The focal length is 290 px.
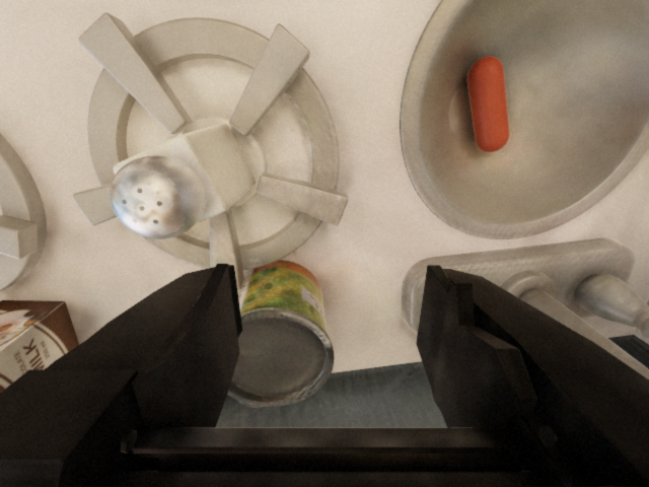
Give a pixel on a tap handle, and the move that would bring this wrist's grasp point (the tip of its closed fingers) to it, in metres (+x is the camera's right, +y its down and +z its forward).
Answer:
(608,295), offset (0.179, 0.017, 0.105)

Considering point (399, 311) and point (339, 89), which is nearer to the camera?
point (339, 89)

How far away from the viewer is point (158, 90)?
0.13 meters

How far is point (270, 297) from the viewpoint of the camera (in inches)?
5.93

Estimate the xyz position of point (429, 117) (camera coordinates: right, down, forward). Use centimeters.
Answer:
(7.6, -9.2, 21.0)

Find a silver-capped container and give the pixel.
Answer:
(167, 175)

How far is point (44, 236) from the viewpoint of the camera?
17.1cm

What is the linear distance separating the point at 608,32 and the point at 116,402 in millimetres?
280

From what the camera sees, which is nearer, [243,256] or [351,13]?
[351,13]

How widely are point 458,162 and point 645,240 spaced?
14.2 cm

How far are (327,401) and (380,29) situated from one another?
237mm

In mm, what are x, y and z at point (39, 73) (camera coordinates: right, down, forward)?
(-140, -83, 141)

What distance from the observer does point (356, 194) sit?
178mm

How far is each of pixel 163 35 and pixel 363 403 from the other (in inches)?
9.76

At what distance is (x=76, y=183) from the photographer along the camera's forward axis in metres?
0.16

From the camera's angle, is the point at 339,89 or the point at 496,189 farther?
the point at 496,189

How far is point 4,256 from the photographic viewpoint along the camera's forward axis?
16.7 centimetres

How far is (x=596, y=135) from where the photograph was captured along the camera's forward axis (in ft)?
0.64

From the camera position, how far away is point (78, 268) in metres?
0.18

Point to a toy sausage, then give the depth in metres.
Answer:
(484, 73), 0.189 metres
